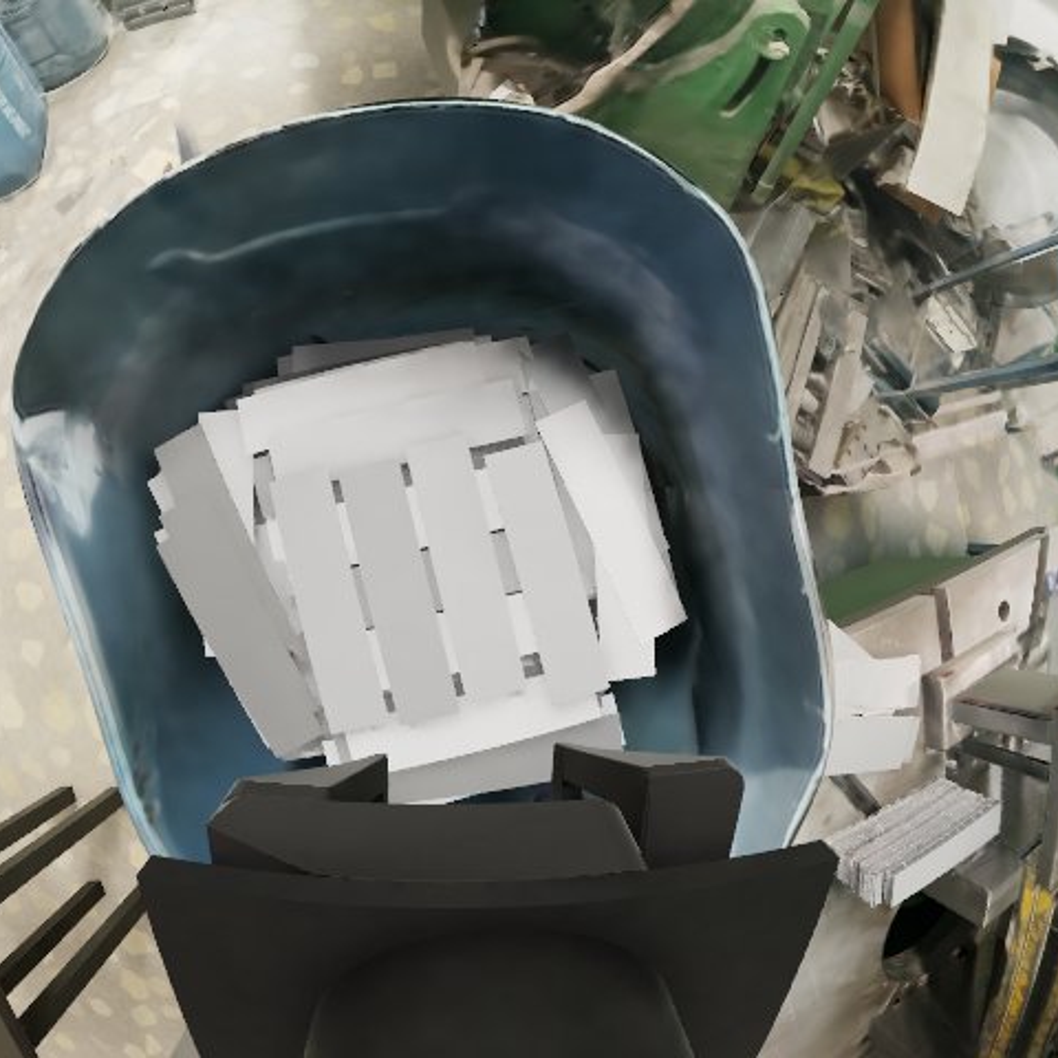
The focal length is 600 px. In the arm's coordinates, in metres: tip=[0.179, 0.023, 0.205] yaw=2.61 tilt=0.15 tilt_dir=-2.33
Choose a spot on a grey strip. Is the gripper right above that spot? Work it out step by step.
Grey strip: at (336, 677)
Going straight down, the gripper lands at: (448, 670)
Offset right in the image ≈ -0.065 m
Offset up in the image ≈ -0.006 m
Image right, in the arm's axes = (cos(yaw), sin(yaw)) = (cos(2.61), sin(2.61)) = (-0.862, 0.507)
Image up, in the arm's axes = (-sin(yaw), cos(yaw)) = (-0.507, -0.862)
Move = offset right × image right + offset up × image up = -0.065 × (-0.862, 0.507) + (-0.006) × (-0.507, -0.862) = (0.059, -0.028) m
New position = tip + move = (0.179, 0.023) + (0.059, -0.028) = (0.238, -0.005) m
Length of the move = √(0.059² + (-0.028)²) = 0.065 m
Lined up (within 0.02 m)? 0.065 ≥ 0.02, so no
